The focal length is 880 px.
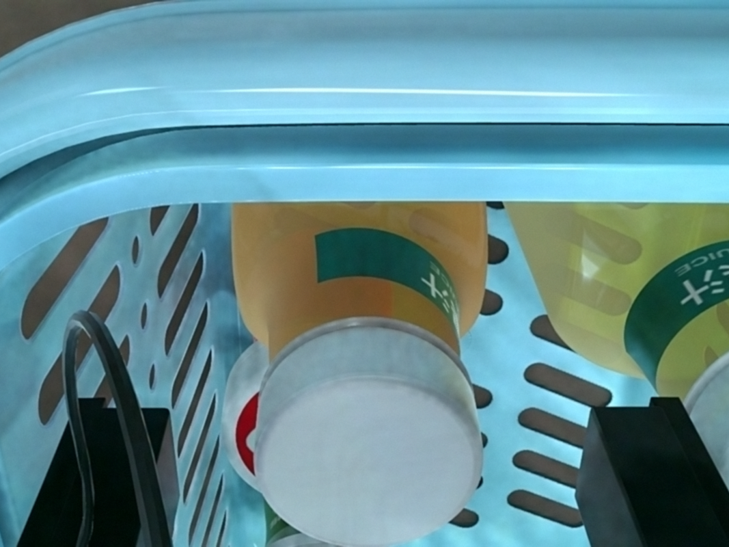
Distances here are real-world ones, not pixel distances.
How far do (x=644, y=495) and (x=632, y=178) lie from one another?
4.8 centimetres

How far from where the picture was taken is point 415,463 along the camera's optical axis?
14.4cm

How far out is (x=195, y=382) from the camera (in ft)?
0.917

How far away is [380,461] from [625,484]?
0.128 feet

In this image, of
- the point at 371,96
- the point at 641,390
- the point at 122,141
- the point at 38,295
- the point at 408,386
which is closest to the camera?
the point at 371,96

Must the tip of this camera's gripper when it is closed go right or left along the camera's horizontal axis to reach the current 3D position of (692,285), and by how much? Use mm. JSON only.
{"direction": "right", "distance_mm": 62}

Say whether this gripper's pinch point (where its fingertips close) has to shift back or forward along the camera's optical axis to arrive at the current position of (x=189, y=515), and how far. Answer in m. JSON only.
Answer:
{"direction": "forward", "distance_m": 0.124}

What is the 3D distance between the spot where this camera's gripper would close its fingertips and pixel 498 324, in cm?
18.0

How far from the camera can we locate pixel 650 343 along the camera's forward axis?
0.177m

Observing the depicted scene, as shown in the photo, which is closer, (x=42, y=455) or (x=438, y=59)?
(x=438, y=59)

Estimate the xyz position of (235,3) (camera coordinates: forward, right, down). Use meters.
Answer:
(0.107, -0.016, -0.033)

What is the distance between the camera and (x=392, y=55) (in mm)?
94

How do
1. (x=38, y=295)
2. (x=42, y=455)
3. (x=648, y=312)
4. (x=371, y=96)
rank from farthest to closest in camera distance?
(x=38, y=295)
(x=648, y=312)
(x=42, y=455)
(x=371, y=96)

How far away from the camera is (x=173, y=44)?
0.096 meters

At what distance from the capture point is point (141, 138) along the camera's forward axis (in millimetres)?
111

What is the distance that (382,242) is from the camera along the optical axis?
17.2 centimetres

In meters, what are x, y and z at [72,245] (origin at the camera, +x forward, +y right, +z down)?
(0.310, -0.104, -0.010)

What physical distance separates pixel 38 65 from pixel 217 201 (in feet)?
0.084

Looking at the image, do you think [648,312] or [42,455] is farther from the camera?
[648,312]

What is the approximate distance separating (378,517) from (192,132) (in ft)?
0.247

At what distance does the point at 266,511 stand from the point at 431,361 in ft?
0.654

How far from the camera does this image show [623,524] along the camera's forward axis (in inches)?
4.88

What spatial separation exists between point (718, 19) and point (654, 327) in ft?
0.278

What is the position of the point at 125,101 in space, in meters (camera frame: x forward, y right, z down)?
(0.093, -0.026, -0.018)

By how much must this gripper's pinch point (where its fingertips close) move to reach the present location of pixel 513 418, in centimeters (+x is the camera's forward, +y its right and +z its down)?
(19.6, 5.7, 3.4)

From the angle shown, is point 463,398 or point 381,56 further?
point 463,398

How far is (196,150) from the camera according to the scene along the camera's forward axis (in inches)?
4.14
